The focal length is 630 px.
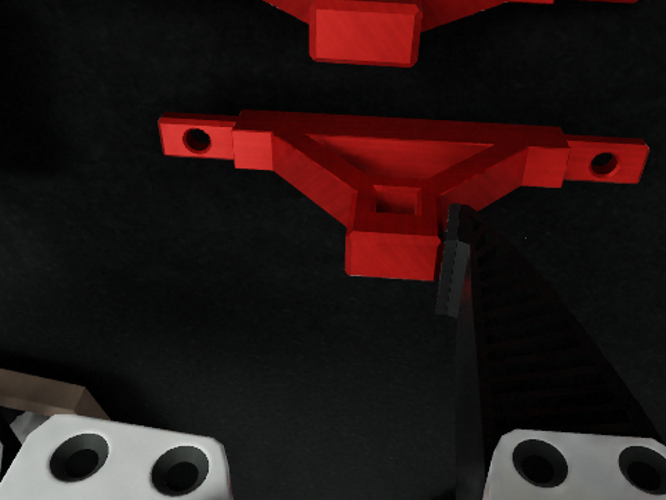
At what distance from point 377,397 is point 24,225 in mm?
129

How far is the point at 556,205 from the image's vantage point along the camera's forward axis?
167 millimetres

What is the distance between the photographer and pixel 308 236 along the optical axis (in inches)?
7.13

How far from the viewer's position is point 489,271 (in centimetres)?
9.6

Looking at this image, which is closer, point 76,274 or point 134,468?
point 134,468

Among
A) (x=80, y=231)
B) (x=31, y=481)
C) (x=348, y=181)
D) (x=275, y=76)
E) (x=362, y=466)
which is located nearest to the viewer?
(x=31, y=481)

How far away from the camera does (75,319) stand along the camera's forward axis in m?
0.213

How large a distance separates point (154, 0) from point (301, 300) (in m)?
0.098

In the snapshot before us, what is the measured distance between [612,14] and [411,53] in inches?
2.62

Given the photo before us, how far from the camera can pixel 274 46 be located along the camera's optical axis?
5.68 inches

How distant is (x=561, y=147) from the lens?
5.20 inches

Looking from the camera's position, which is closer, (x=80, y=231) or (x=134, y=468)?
(x=134, y=468)

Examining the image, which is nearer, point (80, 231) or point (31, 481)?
point (31, 481)

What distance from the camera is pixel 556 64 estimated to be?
0.464ft

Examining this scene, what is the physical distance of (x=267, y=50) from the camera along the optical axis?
0.145m

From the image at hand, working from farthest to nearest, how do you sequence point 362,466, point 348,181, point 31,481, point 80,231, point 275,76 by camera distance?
point 362,466
point 80,231
point 275,76
point 348,181
point 31,481

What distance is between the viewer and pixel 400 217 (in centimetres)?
11.1

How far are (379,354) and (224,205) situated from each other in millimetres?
75

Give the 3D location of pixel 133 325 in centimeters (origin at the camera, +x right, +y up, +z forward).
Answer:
(-6.6, -2.5, 21.2)

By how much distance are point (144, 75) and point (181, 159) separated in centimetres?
2.5

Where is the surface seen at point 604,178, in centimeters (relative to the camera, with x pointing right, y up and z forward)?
(6.1, 1.6, 13.8)

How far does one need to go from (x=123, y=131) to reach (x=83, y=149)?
1.4cm

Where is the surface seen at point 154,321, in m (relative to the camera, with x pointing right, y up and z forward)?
(-0.059, -0.023, 0.210)
